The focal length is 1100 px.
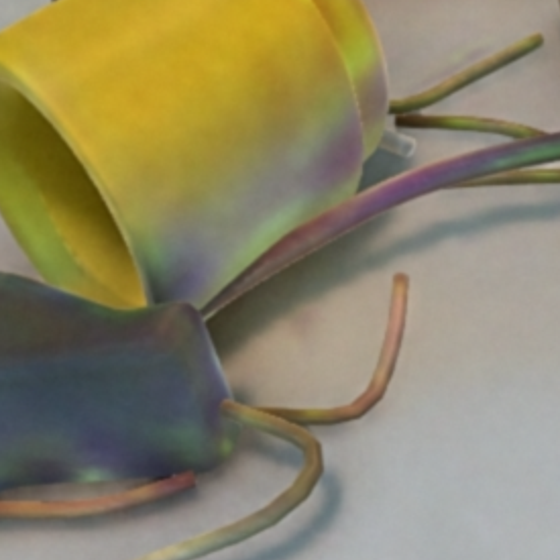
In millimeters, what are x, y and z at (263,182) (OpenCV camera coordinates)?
(-2, -9, 104)

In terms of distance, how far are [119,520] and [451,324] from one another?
3.7 cm

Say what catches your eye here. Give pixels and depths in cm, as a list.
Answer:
- yellow hollow cylinder [208,62]: 9.9 cm

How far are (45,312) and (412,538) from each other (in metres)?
0.037

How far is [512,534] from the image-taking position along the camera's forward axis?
92mm

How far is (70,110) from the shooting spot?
0.092 m

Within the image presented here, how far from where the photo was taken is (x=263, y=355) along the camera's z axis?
0.113 m

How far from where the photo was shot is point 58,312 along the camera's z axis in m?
0.098

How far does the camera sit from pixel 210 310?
0.357ft

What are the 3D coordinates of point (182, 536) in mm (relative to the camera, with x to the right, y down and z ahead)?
(-9, 23, 98)

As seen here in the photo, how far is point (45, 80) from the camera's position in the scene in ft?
0.305

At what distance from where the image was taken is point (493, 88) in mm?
140

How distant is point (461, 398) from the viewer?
0.341 feet
